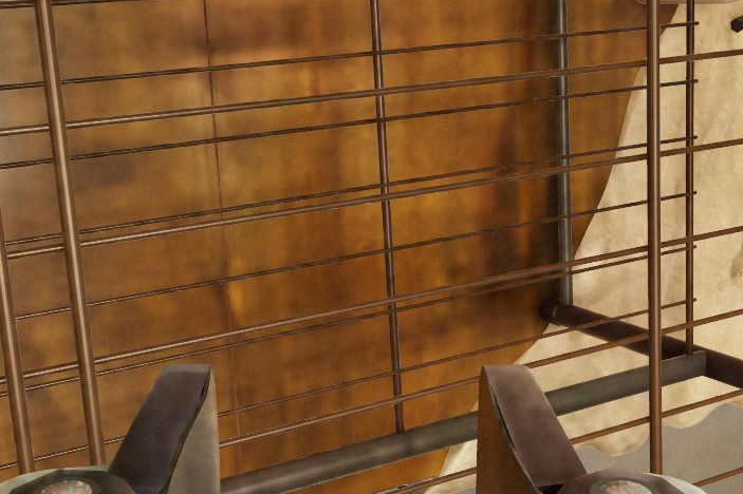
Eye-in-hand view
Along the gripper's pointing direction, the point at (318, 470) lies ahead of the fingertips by 34 cm.
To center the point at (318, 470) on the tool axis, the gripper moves 1 cm to the left and 15 cm down.
